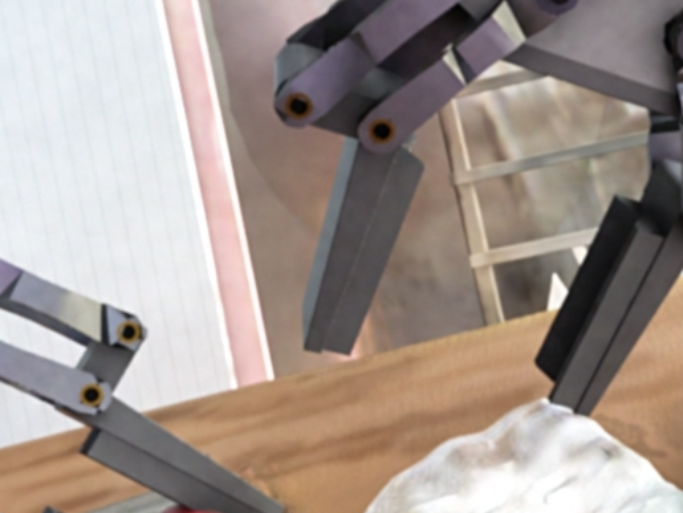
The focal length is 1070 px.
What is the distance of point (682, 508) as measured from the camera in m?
0.551

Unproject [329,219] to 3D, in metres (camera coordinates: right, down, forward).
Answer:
(-0.003, -0.009, 0.270)

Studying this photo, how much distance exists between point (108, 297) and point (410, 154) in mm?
1170

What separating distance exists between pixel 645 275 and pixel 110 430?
0.487 ft

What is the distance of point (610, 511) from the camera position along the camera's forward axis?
0.565 metres

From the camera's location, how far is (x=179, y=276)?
4.417 ft

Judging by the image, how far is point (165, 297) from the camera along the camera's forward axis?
4.447ft

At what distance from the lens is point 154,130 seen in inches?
52.75

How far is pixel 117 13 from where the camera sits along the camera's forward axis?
52.90 inches

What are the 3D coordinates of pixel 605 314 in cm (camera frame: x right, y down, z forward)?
(6.8, 1.5, 27.3)

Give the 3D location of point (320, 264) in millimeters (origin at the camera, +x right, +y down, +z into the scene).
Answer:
(-5, 2, 271)

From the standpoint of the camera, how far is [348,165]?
0.839 ft

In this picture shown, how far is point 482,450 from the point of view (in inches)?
23.74

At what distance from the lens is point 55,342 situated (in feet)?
4.632
